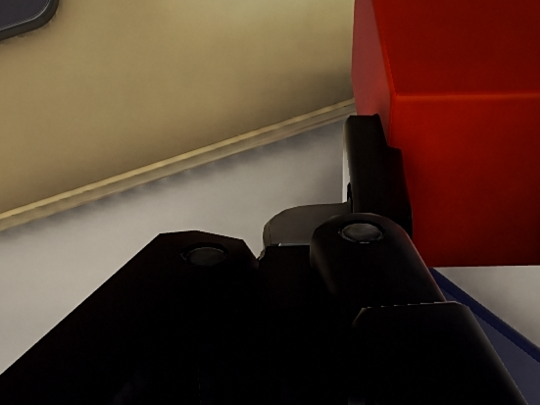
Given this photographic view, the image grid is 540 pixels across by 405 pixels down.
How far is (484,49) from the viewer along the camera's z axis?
0.161 m

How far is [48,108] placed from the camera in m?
0.308

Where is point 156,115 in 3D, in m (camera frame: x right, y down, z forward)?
(-0.032, -0.024, 0.307)

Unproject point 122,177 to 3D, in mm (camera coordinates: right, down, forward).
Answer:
(-36, -6, 267)

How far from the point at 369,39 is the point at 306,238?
0.051m

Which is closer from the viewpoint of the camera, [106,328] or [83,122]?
[106,328]

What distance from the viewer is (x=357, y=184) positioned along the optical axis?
0.481ft

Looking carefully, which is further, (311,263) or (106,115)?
(106,115)

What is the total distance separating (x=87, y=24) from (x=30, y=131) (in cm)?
3.5

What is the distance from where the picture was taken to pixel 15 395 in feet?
0.337

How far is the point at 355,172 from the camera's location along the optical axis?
150 millimetres

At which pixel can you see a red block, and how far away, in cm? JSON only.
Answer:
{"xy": [511, 97], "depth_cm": 15.2}

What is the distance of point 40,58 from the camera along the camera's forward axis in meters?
0.311

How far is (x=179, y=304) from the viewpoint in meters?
0.116

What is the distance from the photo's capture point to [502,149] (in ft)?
0.515

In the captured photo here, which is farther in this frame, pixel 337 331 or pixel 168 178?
pixel 168 178

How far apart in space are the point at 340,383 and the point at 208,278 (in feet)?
0.075
